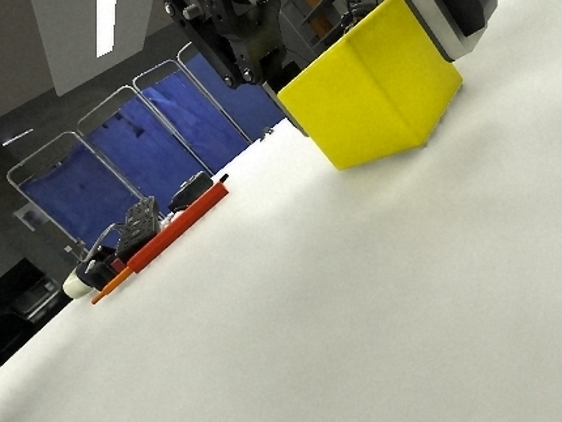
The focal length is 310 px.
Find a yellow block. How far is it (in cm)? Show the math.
Pixel: (362, 106)
Edges: (335, 43), (422, 144)
Size in the image = √((422 − 335)² + (144 − 43)²) = 133 px
Actual size ≈ 4.9 cm
Depth = focal length × actual size ÷ size in the image = 310 × 4.9 ÷ 133 = 11.4 cm
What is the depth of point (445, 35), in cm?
9.1
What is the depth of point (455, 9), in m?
0.088
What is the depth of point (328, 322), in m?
0.078
